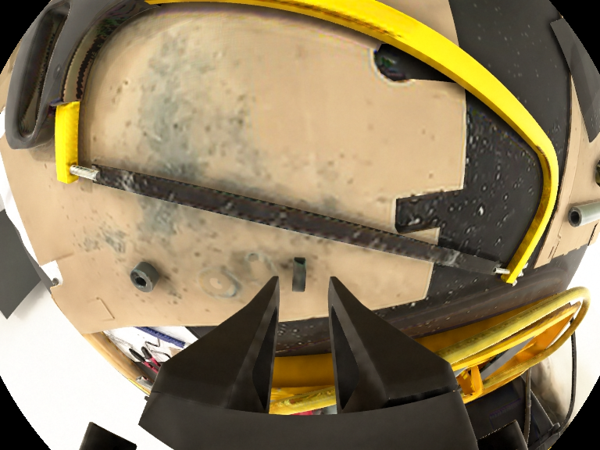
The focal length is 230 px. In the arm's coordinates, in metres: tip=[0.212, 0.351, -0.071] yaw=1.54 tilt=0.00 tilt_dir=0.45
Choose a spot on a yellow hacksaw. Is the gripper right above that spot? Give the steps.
Yellow hacksaw: pixel (467, 76)
Where the gripper would land: (304, 280)
Error right in the picture ≈ 0.074 m
Error up in the picture ≈ 0.108 m
Picture right, in the arm's axes = (cos(yaw), sin(yaw)) = (cos(1.54), sin(1.54)) = (0.031, 1.000)
Picture up, in the arm's axes = (-sin(yaw), cos(yaw)) = (-1.000, 0.031)
Move = error right × picture right + error up × picture up = 0.074 × (0.031, 1.000) + 0.108 × (-1.000, 0.031) = (-0.106, 0.077) m
New position = tip + move = (0.212, 0.351) + (-0.106, 0.077) = (0.106, 0.428) m
Length of the move = √((-0.106)² + 0.077²) = 0.131 m
Lined up (within 0.02 m)? 0.131 ≥ 0.02, so no
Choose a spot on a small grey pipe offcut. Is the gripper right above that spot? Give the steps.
Small grey pipe offcut: pixel (147, 280)
Where the gripper would land: (304, 280)
Error right in the picture ≈ -0.103 m
Error up in the picture ≈ -0.011 m
Picture right, in the arm's axes = (cos(yaw), sin(yaw)) = (cos(1.54), sin(1.54)) = (0.031, 1.000)
Picture up, in the arm's axes = (-sin(yaw), cos(yaw)) = (-1.000, 0.031)
Move = error right × picture right + error up × picture up = -0.103 × (0.031, 1.000) + (-0.011) × (-1.000, 0.031) = (0.008, -0.103) m
New position = tip + move = (0.212, 0.351) + (0.008, -0.103) = (0.220, 0.248) m
Length of the move = √(0.008² + (-0.103)²) = 0.103 m
Lined up (within 0.02 m)? 0.103 ≥ 0.02, so no
